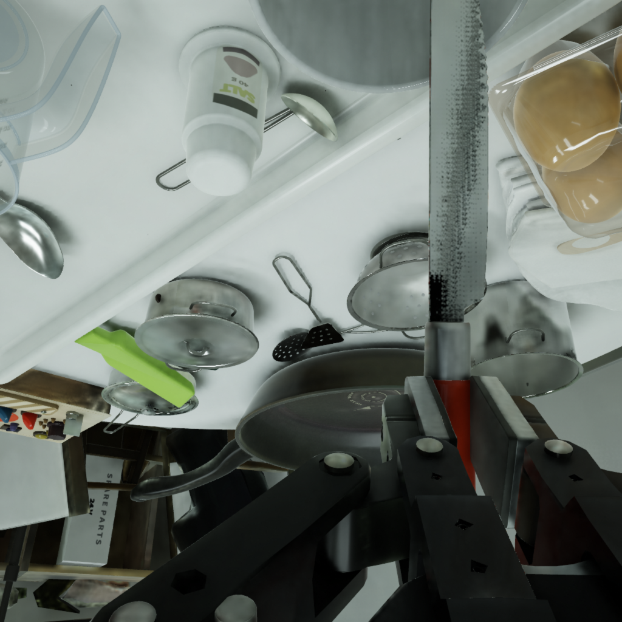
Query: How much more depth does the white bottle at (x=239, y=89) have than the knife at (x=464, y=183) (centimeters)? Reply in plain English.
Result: With the knife at (x=464, y=183) set to zero depth, the white bottle at (x=239, y=89) sits at 11.6 cm.
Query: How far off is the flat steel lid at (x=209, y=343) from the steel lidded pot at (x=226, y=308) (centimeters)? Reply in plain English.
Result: The vector from the steel lidded pot at (x=226, y=308) to the flat steel lid at (x=209, y=343) has a length of 4.0 cm.
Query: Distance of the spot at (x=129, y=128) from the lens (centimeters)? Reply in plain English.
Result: The camera is separated from the spot at (x=129, y=128) by 34.9 cm.
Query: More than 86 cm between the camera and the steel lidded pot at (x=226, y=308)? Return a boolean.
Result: false
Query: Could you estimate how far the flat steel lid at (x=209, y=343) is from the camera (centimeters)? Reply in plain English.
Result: The depth of the flat steel lid at (x=209, y=343) is 50.7 cm.
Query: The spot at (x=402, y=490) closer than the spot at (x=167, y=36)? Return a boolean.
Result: true
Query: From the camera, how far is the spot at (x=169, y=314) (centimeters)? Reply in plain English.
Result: The picture puts the spot at (x=169, y=314) at a depth of 47.0 cm.
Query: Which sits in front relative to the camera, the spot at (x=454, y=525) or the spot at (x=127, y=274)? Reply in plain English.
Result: Of the two, the spot at (x=454, y=525) and the spot at (x=127, y=274), the one nearest the camera is the spot at (x=454, y=525).
